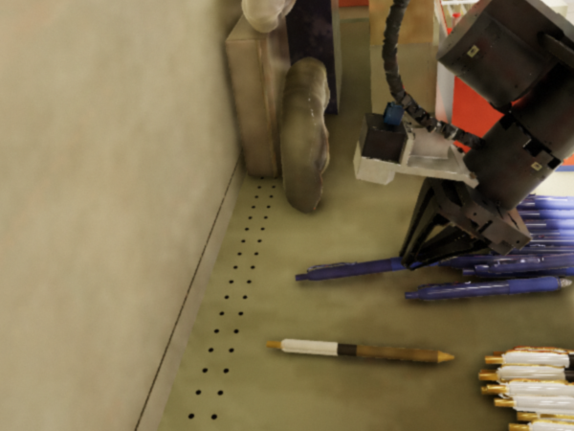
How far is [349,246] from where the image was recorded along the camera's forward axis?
0.536m

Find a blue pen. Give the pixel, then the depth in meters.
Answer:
(381, 266), 0.482 meters

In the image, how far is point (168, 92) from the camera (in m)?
0.423

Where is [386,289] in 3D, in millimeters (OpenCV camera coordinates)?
(88, 66, 483)

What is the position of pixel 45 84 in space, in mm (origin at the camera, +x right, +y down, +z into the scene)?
(-117, -63, 267)

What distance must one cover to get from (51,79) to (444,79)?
0.483 m

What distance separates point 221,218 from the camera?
563 millimetres

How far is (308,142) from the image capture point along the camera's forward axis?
58.6cm

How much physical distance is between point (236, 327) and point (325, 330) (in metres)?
0.076

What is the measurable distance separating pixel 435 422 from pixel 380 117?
22.2cm

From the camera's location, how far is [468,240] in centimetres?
45.2

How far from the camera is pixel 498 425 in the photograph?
36.8cm

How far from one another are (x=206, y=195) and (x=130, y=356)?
7.58 inches

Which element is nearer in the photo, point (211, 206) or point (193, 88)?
point (193, 88)

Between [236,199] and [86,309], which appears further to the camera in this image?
[236,199]

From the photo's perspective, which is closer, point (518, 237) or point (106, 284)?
point (106, 284)

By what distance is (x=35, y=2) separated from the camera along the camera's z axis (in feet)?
0.850

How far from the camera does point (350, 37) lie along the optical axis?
104.3 cm
